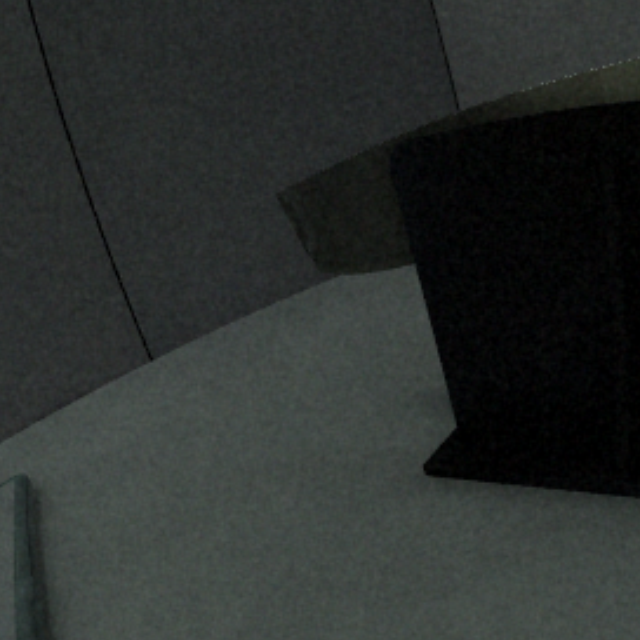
- 3D dist the spot at (554,638) to the spot at (405,201): 15.8 centimeters
- the spot at (172,424) depth (from camera): 39.6 centimeters
- lens-to-spot at (285,424) distance: 33.5 centimeters
- closer one (the spot at (554,638), the spot at (405,201)): the spot at (554,638)
